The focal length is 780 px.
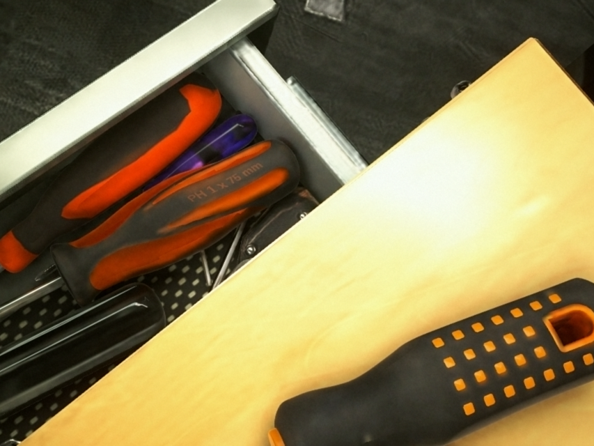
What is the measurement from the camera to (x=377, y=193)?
0.244 metres

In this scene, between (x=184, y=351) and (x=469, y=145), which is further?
(x=469, y=145)

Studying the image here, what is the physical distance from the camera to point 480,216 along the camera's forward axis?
248mm

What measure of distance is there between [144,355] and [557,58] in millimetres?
1247

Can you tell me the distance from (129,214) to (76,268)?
0.030 metres

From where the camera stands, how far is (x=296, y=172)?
1.100 ft

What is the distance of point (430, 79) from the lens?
126.6 centimetres

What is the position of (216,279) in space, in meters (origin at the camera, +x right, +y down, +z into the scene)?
(-0.036, 0.025, 0.343)

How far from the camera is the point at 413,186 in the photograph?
247 millimetres

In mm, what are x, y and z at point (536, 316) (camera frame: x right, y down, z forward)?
(66, 26, 217)

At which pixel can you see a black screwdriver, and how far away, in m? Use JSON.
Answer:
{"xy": [68, 347], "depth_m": 0.303}

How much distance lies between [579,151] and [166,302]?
18.1cm

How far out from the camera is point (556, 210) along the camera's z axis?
0.834 feet

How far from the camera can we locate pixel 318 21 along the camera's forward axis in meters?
1.252

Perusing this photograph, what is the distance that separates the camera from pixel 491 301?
24.2 cm

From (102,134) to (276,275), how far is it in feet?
0.461

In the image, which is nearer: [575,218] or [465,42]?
[575,218]
